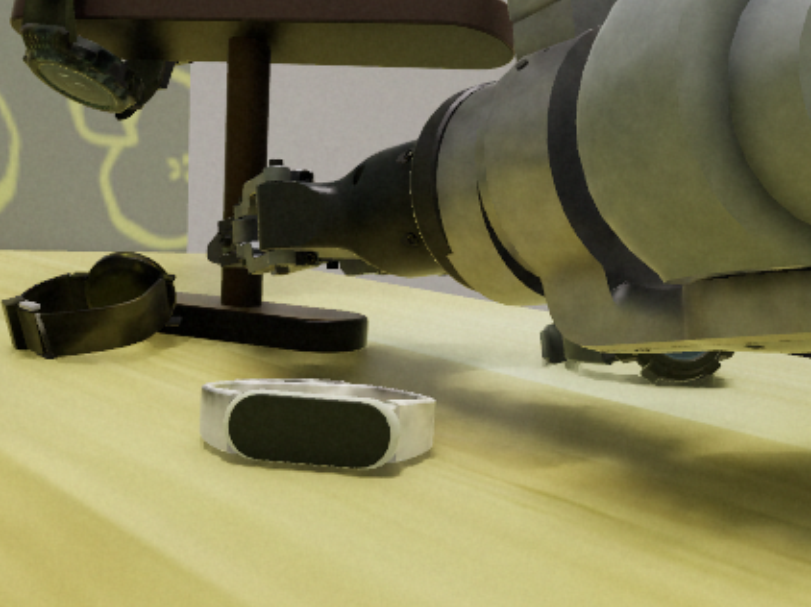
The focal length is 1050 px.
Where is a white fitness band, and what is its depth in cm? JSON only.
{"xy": [300, 410], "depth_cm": 27.4}
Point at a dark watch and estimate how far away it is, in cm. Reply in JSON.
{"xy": [129, 304], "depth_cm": 41.6}
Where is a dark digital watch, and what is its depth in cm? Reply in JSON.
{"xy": [81, 64], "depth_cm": 46.6}
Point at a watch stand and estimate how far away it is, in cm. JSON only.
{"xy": [175, 35], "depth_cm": 47.4}
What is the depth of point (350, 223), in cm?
37.9
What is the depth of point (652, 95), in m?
0.232
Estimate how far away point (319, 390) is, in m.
0.328
